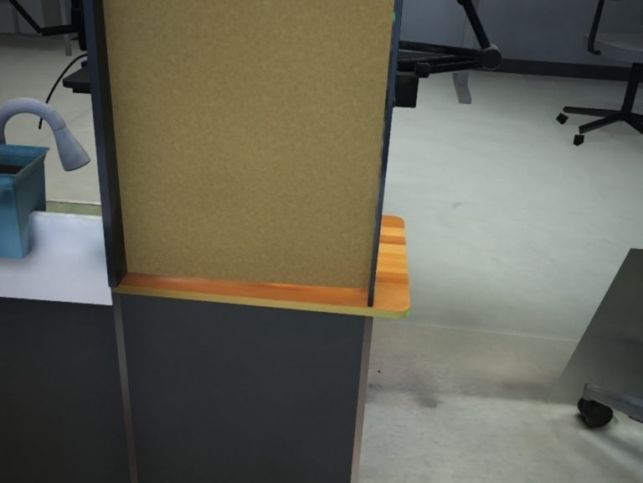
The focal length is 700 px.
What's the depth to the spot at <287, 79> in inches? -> Around 31.7 inches.
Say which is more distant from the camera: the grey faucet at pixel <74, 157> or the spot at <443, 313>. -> The more distant is the spot at <443, 313>.
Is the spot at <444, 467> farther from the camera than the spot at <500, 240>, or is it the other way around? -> The more distant is the spot at <500, 240>.
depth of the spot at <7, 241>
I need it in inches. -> I'd estimate 33.8 inches.
